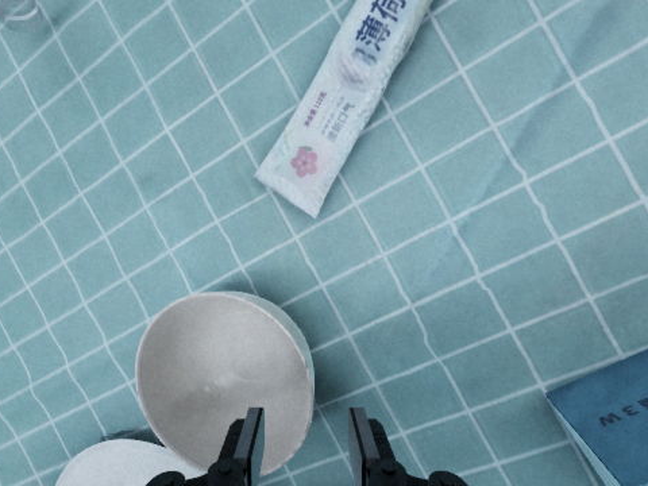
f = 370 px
**need to line up on the white toothpaste tube seen at (319, 111), how much each way
I need it in cm. Positive means right and down.**
(0.8, -16.2)

**Tell me if the tool tip is pointed at the spot at (494, 385) with no more than 5 centimetres of miss. (yes/no)**
No.

**Is the gap between the fingertips and the spot at (115, 139) smaller than 50 centimetres? (yes/no)**
Yes.

**Current distance from fingertips to the spot at (51, 467) (cm)?**
31.4

**how far ahead of the gripper tips is the white toothpaste tube seen at (319, 111) along its axis
I need it in cm.**
8.5

